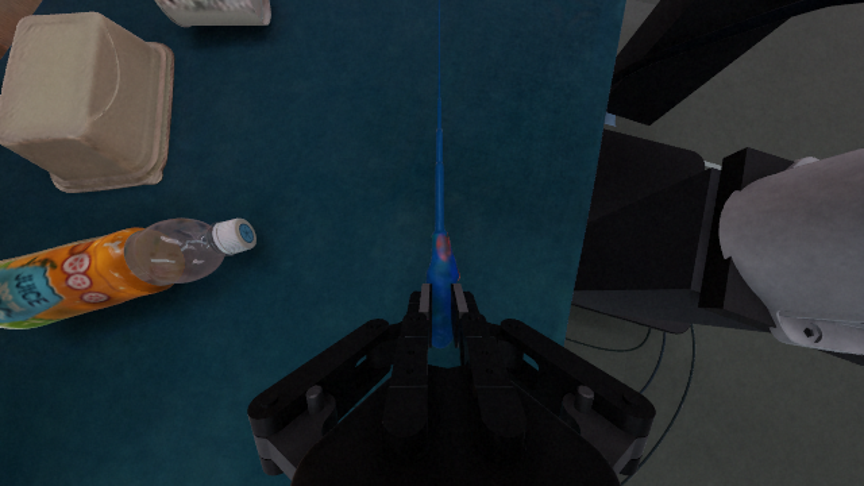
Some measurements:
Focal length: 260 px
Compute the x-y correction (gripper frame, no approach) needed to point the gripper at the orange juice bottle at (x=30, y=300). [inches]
12.3 inches to the left and 0.6 inches down
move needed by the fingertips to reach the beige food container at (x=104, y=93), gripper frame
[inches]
12.5 inches to the left, 5.9 inches up and 5.0 inches forward
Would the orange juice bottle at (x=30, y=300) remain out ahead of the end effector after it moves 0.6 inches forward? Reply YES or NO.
YES
